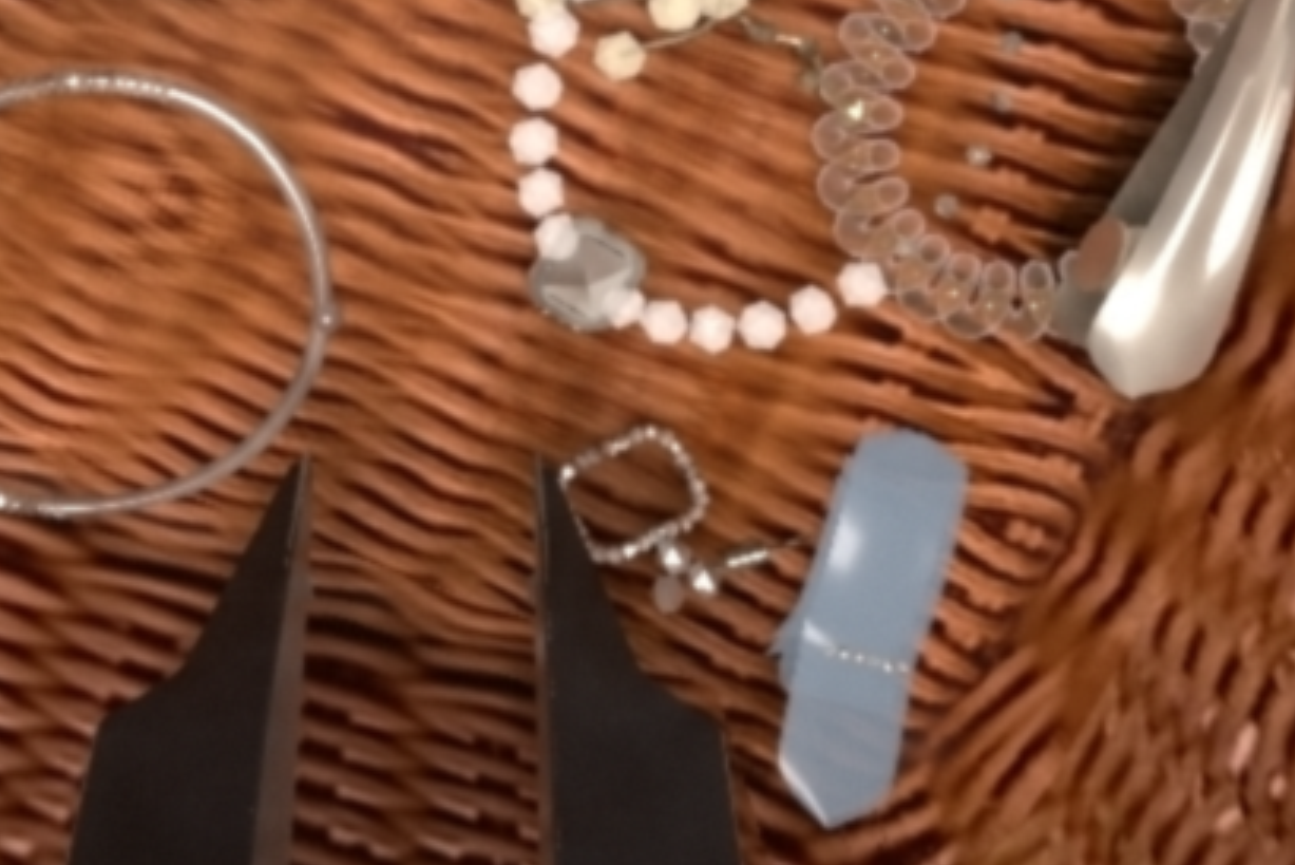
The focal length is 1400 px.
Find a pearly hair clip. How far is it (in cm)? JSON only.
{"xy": [1147, 286], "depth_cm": 15.2}
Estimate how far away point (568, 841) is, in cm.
9.6
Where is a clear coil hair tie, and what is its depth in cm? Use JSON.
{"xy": [903, 26], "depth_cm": 16.0}
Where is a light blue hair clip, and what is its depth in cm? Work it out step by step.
Location: (840, 711)
Opposite edges: (806, 807), (906, 428)
Size in pixels = √((906 - 806)² + (807 - 428)²) = 392 px
Real size ≈ 4.9 cm
Depth = focal length · real size / size in pixels = 1400 · 4.9 / 392 = 17.5 cm
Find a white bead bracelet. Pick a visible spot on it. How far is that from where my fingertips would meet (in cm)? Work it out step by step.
Where the fingertips would meet: at (420, 466), depth ≈ 13.6 cm
White bead bracelet: at (590, 293), depth ≈ 16.3 cm
Forward = object depth - fingertip depth = 16.3 - 13.6 = 2.7 cm
Right of the fingertips ≈ 1.9 cm
Down from the fingertips ≈ -1.6 cm
Distance = √(forward² + right² + down²) = √(2.7² + 1.9² + (-1.6)²) = 3.7 cm
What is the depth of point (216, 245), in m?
0.176
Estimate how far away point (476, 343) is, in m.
0.180
